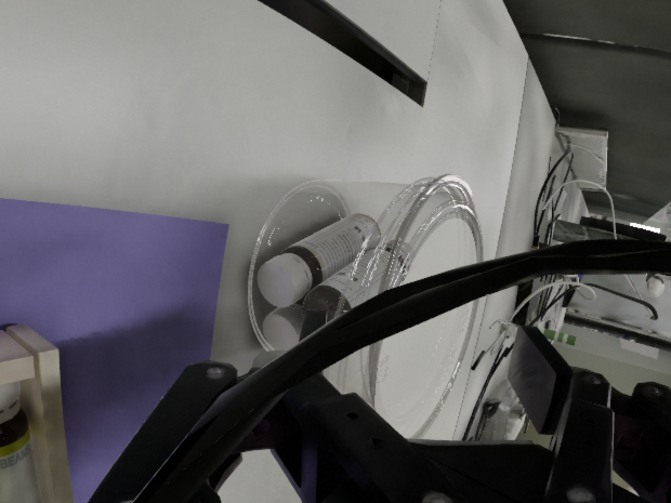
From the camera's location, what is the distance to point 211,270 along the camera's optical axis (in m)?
0.19

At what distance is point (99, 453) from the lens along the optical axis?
5.98 inches

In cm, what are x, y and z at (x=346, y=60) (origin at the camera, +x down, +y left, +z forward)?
(-10.1, -0.5, 24.5)

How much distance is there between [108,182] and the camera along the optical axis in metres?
0.14

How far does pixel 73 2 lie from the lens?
118mm

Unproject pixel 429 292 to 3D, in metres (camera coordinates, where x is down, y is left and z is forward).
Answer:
(0.005, -0.012, 0.064)

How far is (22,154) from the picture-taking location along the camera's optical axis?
11.7 cm

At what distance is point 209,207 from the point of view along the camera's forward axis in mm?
186

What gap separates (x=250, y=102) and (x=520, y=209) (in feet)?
2.04

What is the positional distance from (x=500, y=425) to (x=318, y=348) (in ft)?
2.89

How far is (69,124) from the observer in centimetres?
12.8

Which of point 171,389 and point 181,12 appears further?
point 181,12

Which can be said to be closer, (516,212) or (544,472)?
(544,472)

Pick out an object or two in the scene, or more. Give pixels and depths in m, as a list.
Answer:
- white bottle [0,488]: 0.095 m

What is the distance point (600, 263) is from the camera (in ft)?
0.21

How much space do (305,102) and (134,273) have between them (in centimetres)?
11.5

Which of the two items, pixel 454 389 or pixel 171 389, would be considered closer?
pixel 171 389

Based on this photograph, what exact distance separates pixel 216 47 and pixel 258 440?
0.14 m
